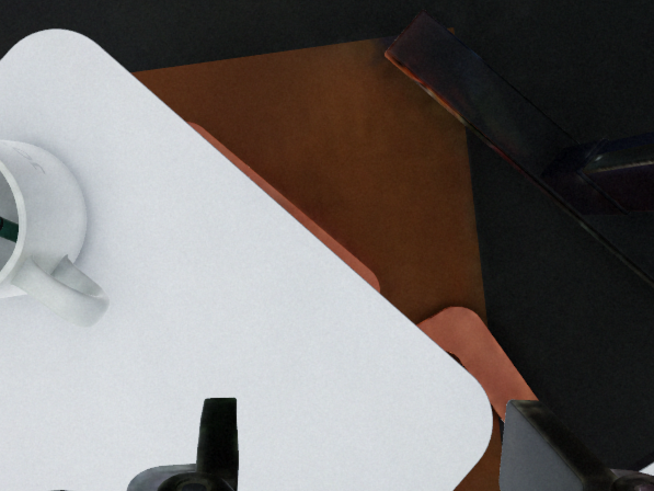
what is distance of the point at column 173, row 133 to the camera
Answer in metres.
0.477 metres
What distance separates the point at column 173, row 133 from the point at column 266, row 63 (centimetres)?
65.1 centimetres
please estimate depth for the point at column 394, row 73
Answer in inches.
43.9 inches
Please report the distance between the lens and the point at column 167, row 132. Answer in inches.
18.8 inches
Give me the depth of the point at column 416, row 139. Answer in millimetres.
1121 millimetres
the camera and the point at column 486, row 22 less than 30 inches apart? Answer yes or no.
no
